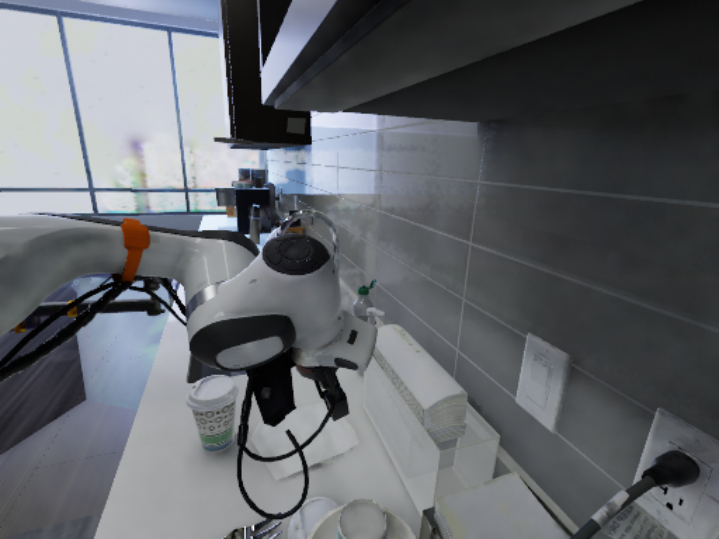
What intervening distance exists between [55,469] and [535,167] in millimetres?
2267

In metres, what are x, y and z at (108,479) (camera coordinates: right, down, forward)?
(-1.127, 0.944, 1.587)

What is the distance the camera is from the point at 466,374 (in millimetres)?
643

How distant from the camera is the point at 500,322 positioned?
1.804 feet

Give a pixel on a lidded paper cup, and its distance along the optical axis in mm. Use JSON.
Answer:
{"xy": [222, 420], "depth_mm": 648}

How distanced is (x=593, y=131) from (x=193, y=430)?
33.02 inches

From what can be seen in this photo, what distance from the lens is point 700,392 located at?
0.317m

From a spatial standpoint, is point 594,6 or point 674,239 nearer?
point 594,6

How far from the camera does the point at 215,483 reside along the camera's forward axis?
60.7 centimetres

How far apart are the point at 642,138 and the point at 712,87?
2.51 inches

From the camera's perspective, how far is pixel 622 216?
0.368 m

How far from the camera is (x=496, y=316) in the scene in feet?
1.831

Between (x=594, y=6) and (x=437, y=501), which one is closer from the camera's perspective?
(x=594, y=6)

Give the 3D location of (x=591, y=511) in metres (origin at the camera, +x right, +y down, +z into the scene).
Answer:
(0.281, 0.293, 0.427)

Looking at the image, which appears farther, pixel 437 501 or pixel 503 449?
pixel 503 449

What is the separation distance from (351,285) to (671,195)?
970mm

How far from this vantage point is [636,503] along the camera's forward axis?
37.1 centimetres

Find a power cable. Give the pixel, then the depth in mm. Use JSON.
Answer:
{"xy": [622, 521], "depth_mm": 296}

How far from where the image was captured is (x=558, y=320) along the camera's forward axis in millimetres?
451

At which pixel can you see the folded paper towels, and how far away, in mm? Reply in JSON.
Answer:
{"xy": [398, 343], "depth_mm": 690}
